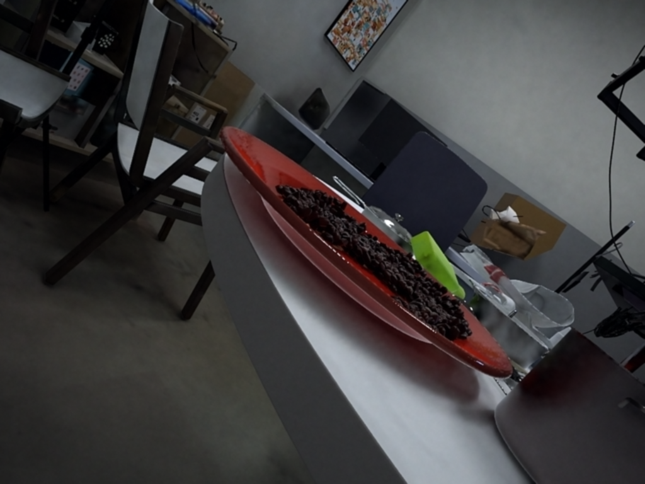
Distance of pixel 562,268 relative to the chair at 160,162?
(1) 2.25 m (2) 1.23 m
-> 1
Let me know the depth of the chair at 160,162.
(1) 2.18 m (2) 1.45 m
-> 2
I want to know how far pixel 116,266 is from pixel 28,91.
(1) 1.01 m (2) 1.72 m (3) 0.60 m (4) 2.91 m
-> 3
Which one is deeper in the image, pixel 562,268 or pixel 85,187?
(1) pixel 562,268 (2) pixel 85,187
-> 1
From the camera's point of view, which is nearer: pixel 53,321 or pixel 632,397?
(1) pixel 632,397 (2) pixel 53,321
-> 1
